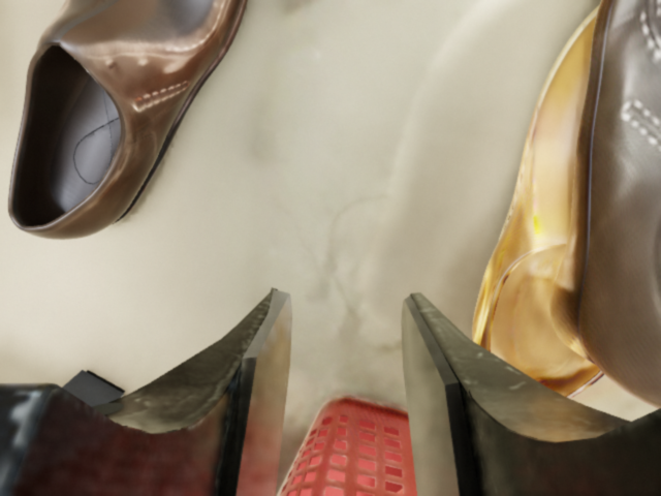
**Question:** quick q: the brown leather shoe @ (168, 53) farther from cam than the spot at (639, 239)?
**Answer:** Yes.

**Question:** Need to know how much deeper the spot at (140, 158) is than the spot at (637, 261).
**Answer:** By about 105 millimeters.

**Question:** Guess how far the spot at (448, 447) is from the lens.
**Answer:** The camera is 86 millimeters from the spot at (448, 447).

